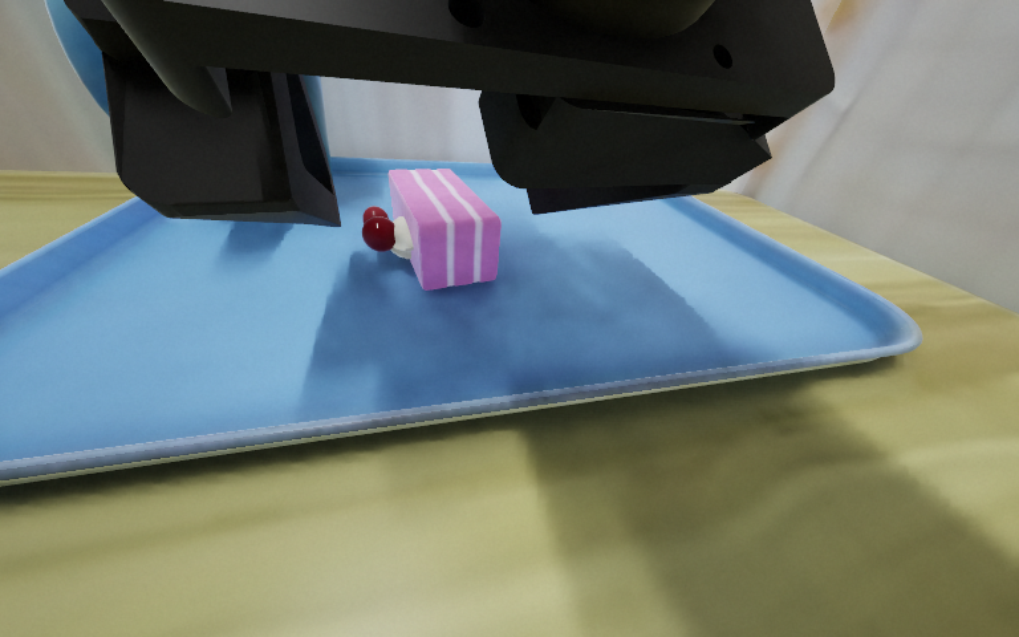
**Is the pink pastry more than 0.02 meters in width?**
yes

**camera to the pink pastry distance pls
Roughly is fine.**
About 0.12 meters from the camera.

